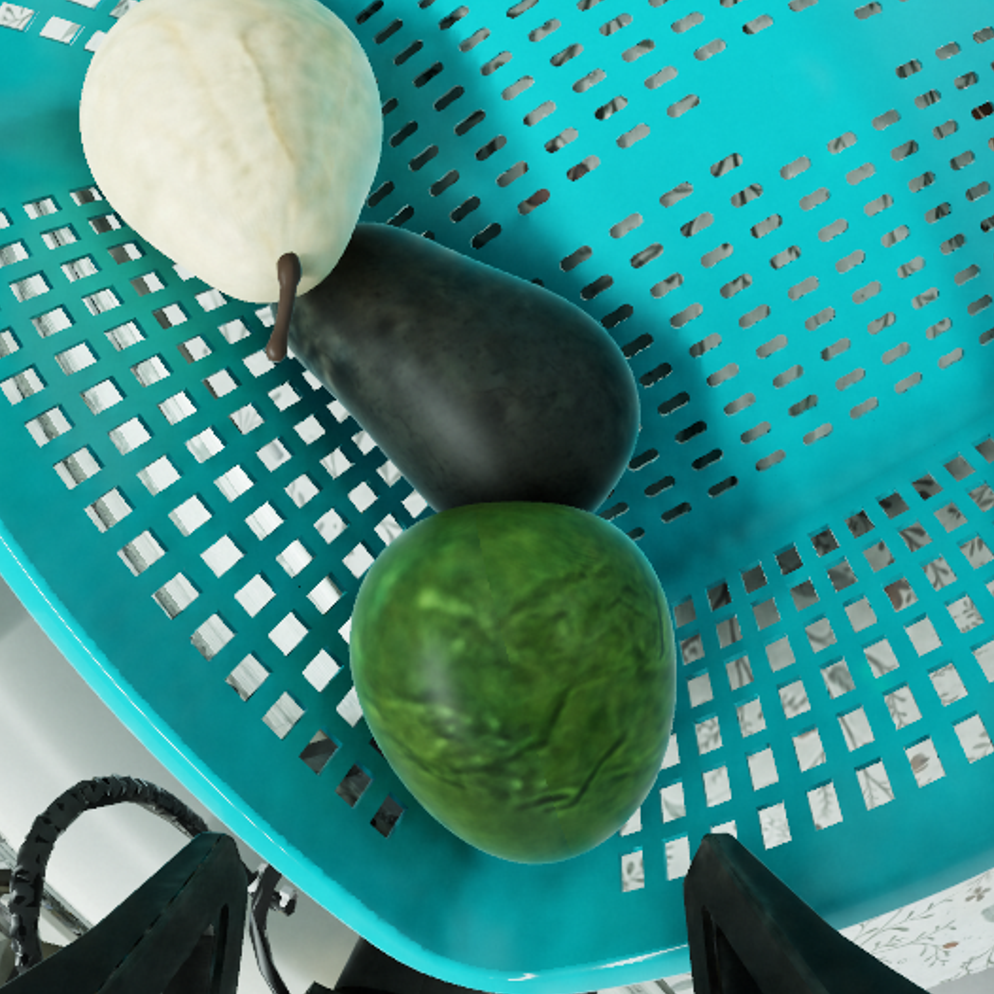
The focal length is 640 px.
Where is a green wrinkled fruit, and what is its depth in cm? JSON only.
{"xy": [479, 669], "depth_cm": 9.2}
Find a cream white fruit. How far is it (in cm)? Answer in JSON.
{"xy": [231, 84], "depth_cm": 8.1}
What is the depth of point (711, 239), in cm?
13.4
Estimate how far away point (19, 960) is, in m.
0.139
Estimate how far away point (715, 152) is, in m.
0.123
